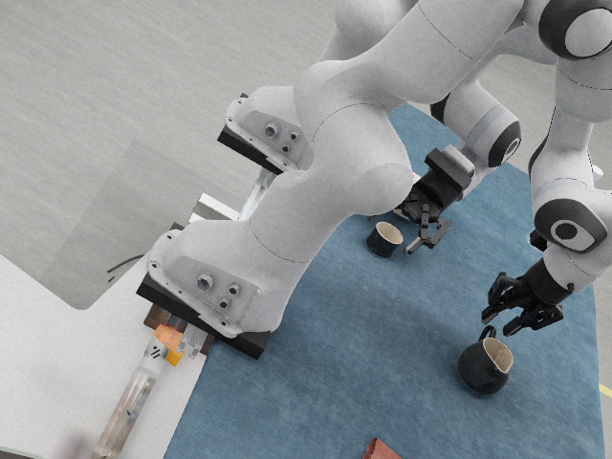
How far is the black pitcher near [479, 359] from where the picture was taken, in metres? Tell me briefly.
I'd estimate 1.77 m.
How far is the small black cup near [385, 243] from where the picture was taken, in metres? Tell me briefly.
I'd estimate 1.94 m.
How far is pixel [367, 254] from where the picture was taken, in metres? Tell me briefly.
I'd estimate 1.94 m.
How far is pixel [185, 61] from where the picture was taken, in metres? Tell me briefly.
I'd estimate 3.71 m.
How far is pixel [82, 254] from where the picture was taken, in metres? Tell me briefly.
I'd estimate 2.71 m.
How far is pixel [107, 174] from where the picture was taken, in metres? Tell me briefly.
I'd estimate 3.01 m.
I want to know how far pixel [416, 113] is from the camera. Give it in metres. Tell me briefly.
The depth is 2.50 m.
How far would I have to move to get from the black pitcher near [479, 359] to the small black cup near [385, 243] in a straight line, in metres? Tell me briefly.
Somewhere around 0.29 m.
